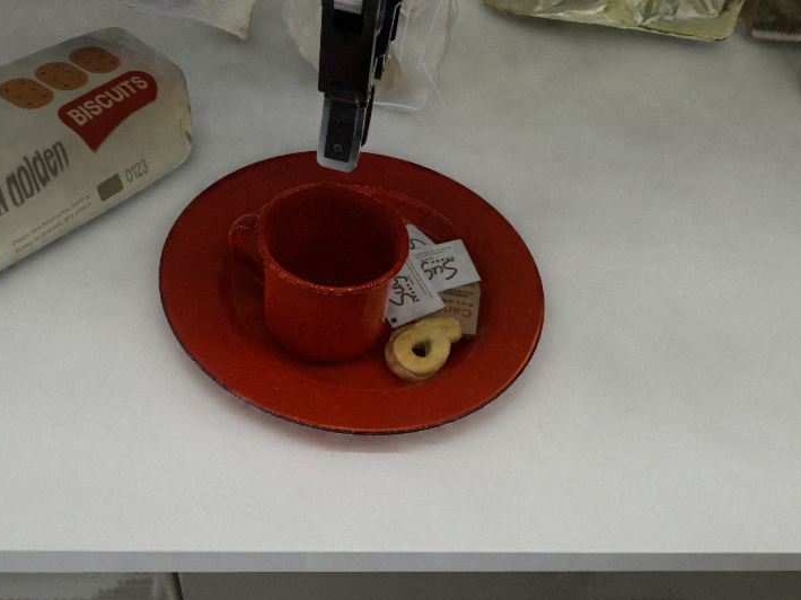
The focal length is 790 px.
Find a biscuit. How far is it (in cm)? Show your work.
Position in the image: (431, 334)
Edge pixels: (386, 361), (461, 337)
Span in pixels = sqrt((461 - 386)^2 + (361 - 337)^2) = 79 px
Actual span: about 5.3 cm
Distance = focal length * actual span / span in pixels = 790 * 5.3 / 79 = 53.0 cm
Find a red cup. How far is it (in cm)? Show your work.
Position in the image: (316, 306)
Edge pixels: (292, 188), (372, 343)
Span in pixels = sqrt((372 - 292)^2 + (343 - 188)^2) = 174 px
Actual span: about 10.8 cm
Distance = focal length * actual span / span in pixels = 790 * 10.8 / 174 = 49.0 cm
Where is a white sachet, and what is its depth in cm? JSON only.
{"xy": [438, 263], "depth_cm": 57.3}
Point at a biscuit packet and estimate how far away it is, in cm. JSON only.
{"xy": [72, 105], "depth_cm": 51.0}
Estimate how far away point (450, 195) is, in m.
0.61
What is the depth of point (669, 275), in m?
0.63
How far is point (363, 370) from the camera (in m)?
0.51
